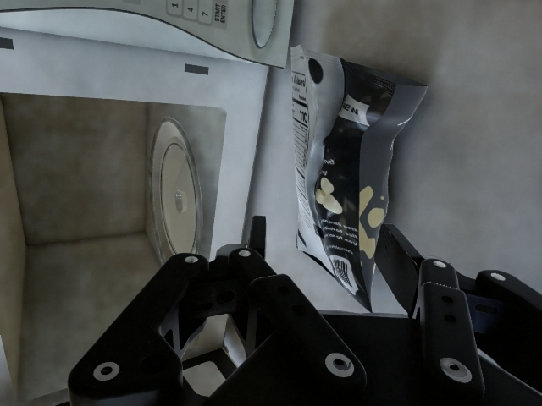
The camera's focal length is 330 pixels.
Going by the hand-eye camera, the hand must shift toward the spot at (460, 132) up.
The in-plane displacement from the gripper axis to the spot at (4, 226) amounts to 36 centimeters to the left and 10 centimeters down.
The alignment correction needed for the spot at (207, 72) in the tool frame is 8 centimeters to the left and 8 centimeters up.
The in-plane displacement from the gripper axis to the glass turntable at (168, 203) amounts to 18 centimeters to the left and 10 centimeters down.
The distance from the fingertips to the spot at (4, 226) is 43 centimeters.
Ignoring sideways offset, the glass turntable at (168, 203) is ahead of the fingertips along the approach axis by 32 centimeters.
